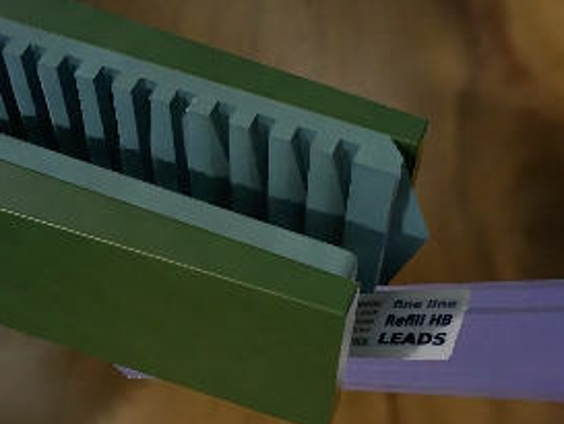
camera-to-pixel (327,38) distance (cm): 21.0
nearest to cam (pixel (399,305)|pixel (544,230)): pixel (399,305)
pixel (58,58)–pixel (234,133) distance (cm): 1.9
